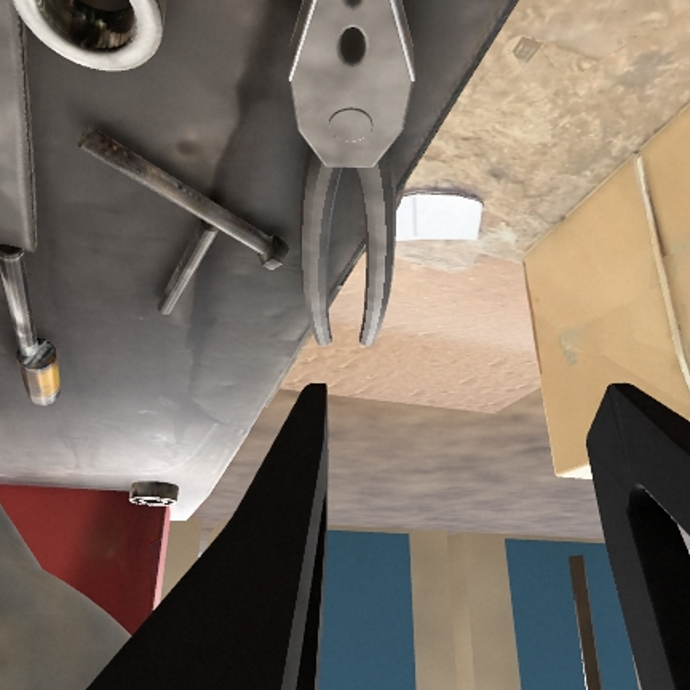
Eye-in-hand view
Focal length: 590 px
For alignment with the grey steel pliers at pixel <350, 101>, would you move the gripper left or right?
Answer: left
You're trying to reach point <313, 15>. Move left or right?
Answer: left
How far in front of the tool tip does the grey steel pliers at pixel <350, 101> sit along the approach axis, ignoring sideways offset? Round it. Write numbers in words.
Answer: seven centimetres
